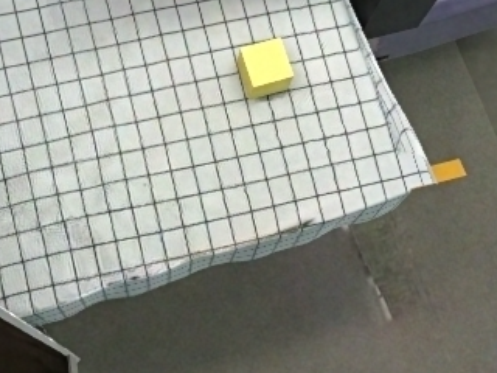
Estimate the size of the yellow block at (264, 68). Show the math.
True size ≈ 9.2 cm
Opposite edges: (256, 43), (273, 93)
Size in pixels = sqrt((273 - 256)^2 + (93 - 43)^2) = 53 px
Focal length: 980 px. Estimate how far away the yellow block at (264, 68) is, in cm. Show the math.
Distance from the camera = focal length * true size / size in pixels = 980 * 9.2 / 53 = 170.1 cm
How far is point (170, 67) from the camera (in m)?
1.638
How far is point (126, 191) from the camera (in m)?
1.570
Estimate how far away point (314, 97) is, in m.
1.657
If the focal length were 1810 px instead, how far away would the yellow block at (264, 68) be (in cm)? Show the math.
Distance from the camera = focal length * true size / size in pixels = 1810 * 9.2 / 53 = 314.2 cm
